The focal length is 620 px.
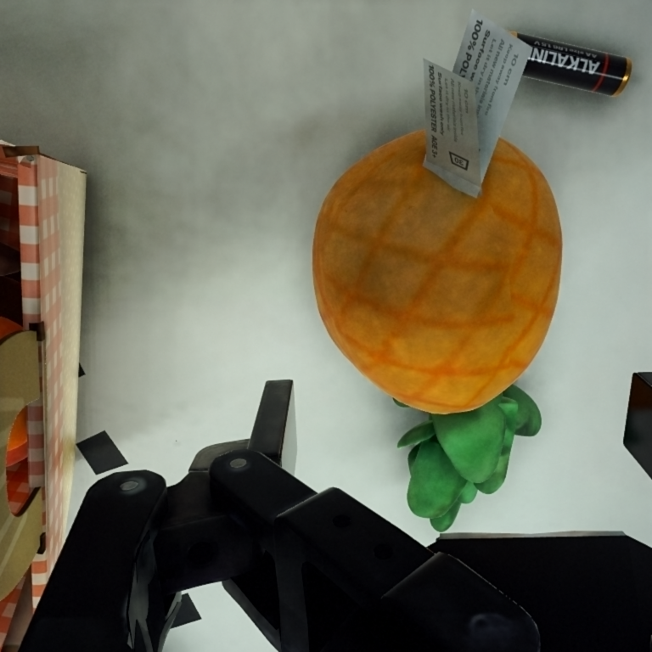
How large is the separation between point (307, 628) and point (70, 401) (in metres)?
0.180

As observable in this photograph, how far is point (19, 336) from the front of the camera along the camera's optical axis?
167 mm

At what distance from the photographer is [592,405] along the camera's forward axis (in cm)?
28.6

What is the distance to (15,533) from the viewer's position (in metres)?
0.180

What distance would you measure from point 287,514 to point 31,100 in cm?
22.5

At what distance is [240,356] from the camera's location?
28.3 cm

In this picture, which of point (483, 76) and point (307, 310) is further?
point (307, 310)

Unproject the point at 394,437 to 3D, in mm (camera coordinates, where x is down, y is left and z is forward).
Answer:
(53, -32, 294)

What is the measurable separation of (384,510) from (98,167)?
206mm

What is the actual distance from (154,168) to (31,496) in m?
0.136

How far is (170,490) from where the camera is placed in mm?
118

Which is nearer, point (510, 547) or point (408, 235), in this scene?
point (510, 547)

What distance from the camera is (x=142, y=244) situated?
0.267 m

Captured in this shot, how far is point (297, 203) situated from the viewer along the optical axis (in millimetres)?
259

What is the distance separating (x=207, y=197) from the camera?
0.260 m

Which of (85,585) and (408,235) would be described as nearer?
(85,585)

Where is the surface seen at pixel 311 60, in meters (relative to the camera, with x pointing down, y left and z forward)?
(-0.103, 0.006, 0.241)
